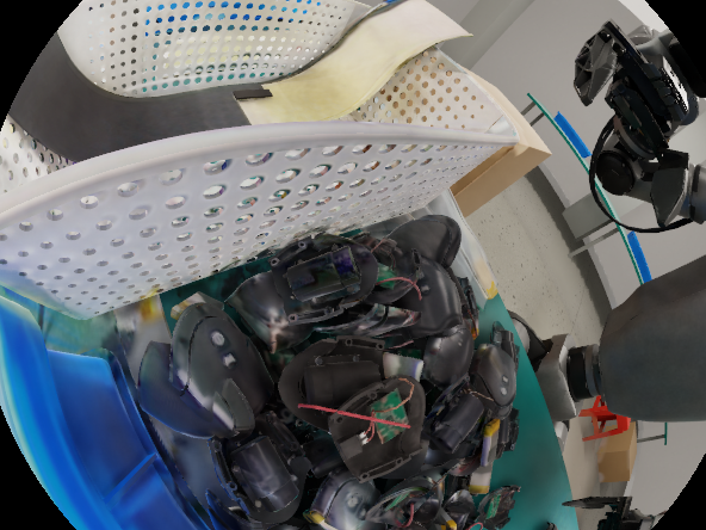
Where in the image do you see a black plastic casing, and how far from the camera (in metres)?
(396, 266), 0.181 metres

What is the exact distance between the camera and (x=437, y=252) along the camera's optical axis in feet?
0.644

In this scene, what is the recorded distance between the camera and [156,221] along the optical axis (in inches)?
2.78

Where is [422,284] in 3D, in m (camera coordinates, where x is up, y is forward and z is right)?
(-0.014, 0.182, 0.049)

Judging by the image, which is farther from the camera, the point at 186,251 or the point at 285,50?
the point at 285,50

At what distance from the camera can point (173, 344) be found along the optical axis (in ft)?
0.316

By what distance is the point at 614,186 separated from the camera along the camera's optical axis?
0.689 ft

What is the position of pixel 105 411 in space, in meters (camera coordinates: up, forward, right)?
(-0.071, 0.077, -0.123)

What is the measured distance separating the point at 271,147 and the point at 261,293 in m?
0.103

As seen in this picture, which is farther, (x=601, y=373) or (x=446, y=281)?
(x=601, y=373)

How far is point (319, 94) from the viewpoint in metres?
0.255

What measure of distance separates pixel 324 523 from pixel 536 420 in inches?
10.77

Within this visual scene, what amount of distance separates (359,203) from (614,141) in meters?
0.347

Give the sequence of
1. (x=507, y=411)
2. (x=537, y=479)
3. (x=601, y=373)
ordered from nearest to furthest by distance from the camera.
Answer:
(x=507, y=411), (x=537, y=479), (x=601, y=373)

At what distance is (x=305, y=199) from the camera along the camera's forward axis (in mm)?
115

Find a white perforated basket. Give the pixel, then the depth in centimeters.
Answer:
(72, 285), 7.0 centimeters

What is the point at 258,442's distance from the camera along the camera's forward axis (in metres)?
0.101

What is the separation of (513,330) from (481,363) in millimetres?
123

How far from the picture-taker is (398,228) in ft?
0.703
